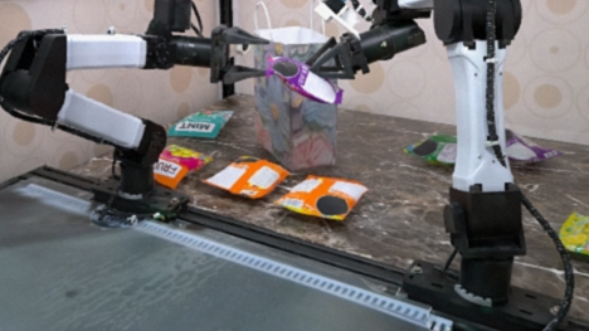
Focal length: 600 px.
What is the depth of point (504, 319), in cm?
76.6
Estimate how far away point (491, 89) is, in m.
0.761
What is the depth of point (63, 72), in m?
0.903
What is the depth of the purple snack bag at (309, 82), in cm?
105.9
